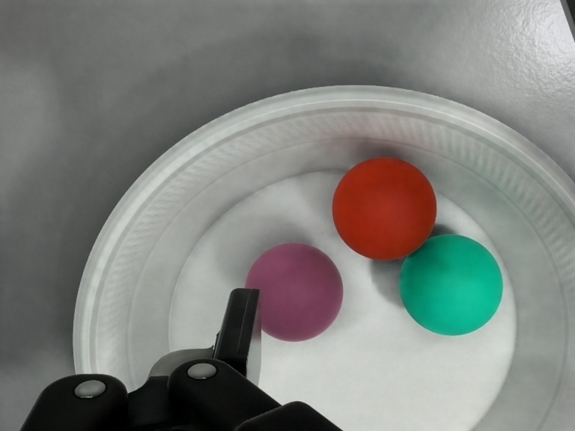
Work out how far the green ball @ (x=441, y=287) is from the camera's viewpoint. roughly 23.8 centimeters
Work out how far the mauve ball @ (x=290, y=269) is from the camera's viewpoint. roughly 24.3 centimeters
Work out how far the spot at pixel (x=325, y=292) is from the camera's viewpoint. roughly 24.4 centimeters
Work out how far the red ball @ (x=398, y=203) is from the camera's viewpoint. roughly 22.9 centimeters
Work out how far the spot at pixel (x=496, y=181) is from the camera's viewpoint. roughly 24.8 centimeters
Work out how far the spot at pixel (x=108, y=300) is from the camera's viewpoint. roughly 26.4 centimeters
